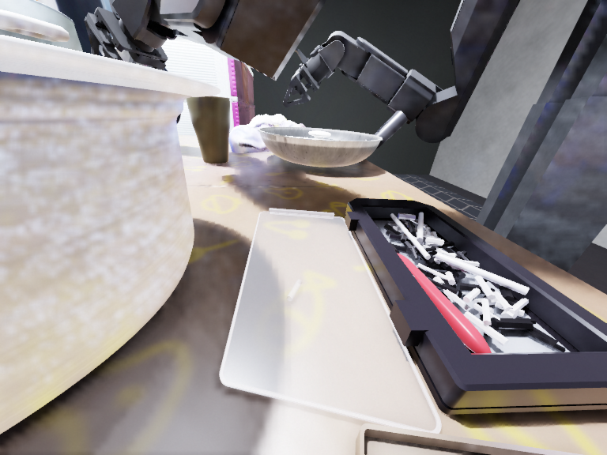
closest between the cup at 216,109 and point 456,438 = point 456,438
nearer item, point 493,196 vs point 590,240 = point 590,240
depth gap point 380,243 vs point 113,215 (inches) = 3.5
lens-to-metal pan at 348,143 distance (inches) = 15.2
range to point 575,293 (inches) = 6.3
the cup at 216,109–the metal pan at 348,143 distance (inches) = 9.5
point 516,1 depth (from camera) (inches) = 15.4
